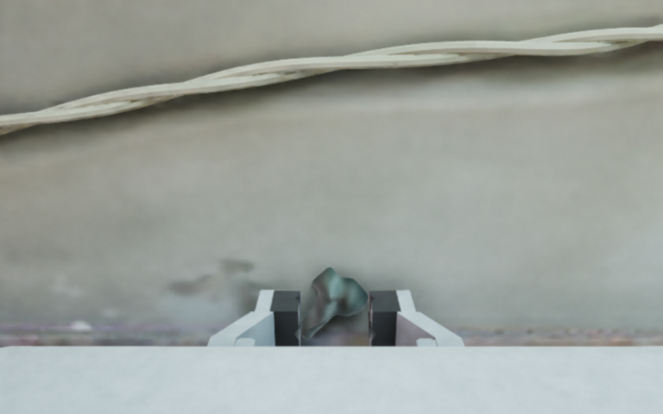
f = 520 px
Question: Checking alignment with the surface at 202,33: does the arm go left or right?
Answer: Left, that's it.

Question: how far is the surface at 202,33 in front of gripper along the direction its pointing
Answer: Still 11 millimeters.

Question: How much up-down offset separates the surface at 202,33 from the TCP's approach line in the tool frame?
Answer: Looks like 95 millimeters up.

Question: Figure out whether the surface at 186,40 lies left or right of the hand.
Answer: Left!

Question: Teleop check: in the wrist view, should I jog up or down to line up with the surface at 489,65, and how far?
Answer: Just 85 millimeters up.

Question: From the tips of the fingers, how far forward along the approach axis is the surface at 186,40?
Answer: Close to 11 millimeters.

